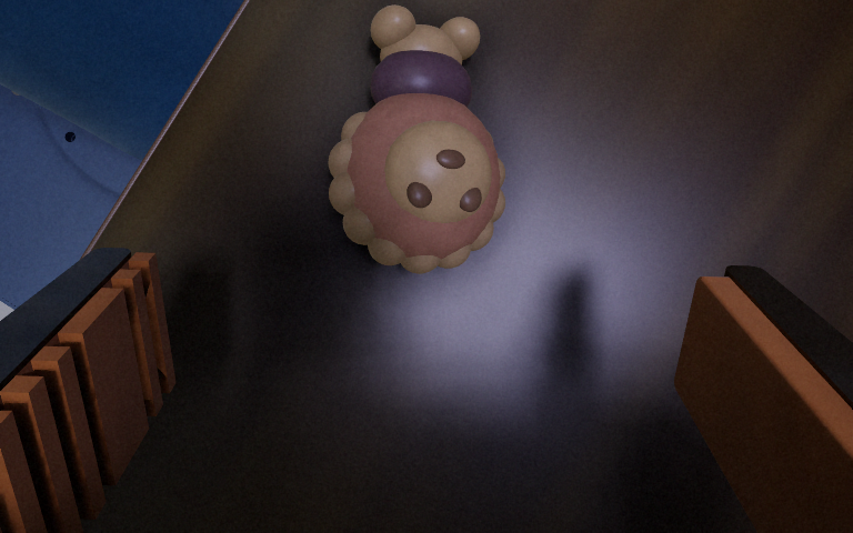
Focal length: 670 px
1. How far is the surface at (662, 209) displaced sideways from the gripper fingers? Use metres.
right 0.041 metres
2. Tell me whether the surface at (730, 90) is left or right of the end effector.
right
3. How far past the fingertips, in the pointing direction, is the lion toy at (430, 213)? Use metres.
0.028 metres
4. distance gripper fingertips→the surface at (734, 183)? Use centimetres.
7.4 centimetres
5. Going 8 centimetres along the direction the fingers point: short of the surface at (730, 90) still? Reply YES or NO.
NO
